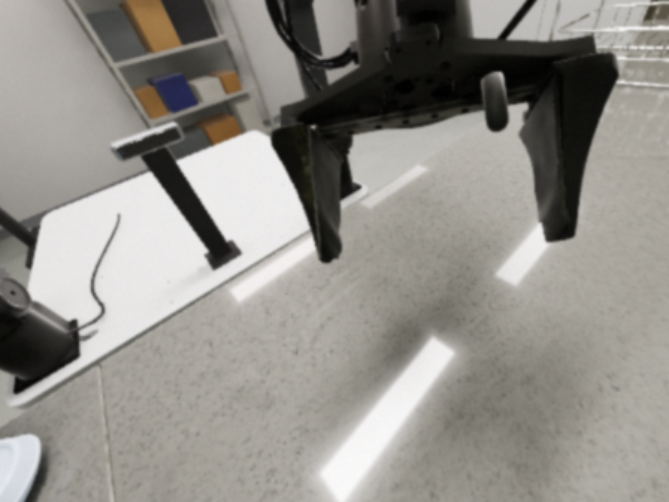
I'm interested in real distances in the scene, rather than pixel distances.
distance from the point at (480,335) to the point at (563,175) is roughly 186 mm
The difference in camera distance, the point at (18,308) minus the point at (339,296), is 93 mm.
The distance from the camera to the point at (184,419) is 267 mm.
